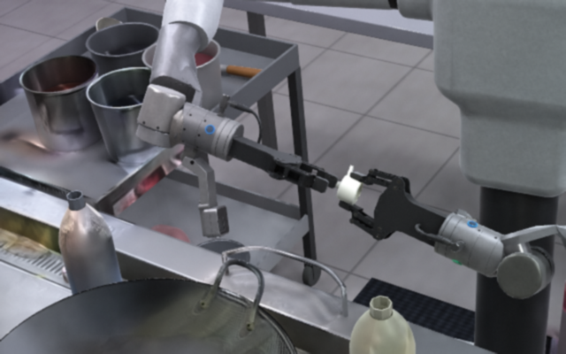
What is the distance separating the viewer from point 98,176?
2.129m

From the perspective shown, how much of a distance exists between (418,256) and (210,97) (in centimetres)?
99.8

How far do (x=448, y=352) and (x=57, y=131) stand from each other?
3.519 feet

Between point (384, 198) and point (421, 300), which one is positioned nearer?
point (384, 198)

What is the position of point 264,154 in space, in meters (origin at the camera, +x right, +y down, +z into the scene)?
(-0.025, -0.031, 1.360)

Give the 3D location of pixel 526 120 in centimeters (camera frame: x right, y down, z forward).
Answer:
(36.4, -8.4, 147.6)

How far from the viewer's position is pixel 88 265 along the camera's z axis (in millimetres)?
1618

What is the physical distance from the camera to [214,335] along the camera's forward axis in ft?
4.855

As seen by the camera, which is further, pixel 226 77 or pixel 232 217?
pixel 232 217

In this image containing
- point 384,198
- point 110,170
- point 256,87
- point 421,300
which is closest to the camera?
point 384,198

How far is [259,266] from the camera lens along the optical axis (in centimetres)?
256.6

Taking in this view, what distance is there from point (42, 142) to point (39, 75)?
0.156 m

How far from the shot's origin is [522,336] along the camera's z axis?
5.739 ft

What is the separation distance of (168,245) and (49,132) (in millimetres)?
546

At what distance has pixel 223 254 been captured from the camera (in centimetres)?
169.7

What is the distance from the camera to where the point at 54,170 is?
7.101 ft

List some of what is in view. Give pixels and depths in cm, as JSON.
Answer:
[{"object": "metal pot", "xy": [66, 127], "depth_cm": 218.2}, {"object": "plastic sauce bottle", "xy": [95, 251], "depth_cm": 160.8}]

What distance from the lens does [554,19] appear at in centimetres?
135.2
